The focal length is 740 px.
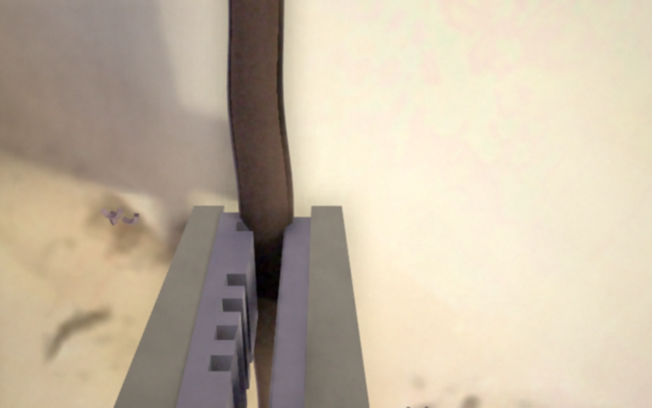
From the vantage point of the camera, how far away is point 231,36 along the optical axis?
73 millimetres

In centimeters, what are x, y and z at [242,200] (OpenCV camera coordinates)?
(-0.9, 0.0, 8.3)

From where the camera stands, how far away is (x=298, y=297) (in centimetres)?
7.3

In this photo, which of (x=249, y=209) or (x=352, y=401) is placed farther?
(x=249, y=209)

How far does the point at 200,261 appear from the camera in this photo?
0.255ft

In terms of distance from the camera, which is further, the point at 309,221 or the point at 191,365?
the point at 309,221

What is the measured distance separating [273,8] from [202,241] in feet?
0.09

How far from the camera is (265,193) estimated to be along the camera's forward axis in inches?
3.20

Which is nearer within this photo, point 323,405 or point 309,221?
point 323,405

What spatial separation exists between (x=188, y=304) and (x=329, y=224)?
0.065 feet

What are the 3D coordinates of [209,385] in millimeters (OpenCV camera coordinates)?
(-10, 15, 62)

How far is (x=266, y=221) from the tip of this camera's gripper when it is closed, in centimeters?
0.7

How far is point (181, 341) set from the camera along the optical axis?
0.07 metres

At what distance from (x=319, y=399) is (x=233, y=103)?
32 millimetres

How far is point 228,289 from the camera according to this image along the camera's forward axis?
7.3 centimetres

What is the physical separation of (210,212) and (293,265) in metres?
0.01

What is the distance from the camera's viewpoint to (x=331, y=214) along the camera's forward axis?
8.6 centimetres

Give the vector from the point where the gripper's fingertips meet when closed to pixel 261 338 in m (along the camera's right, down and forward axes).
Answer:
(-0.001, 0.011, 0.003)

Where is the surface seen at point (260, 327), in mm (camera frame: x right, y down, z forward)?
(-8, 15, 92)

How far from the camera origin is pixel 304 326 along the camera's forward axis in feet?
0.23

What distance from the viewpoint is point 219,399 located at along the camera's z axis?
61 millimetres

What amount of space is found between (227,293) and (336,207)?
0.77 inches
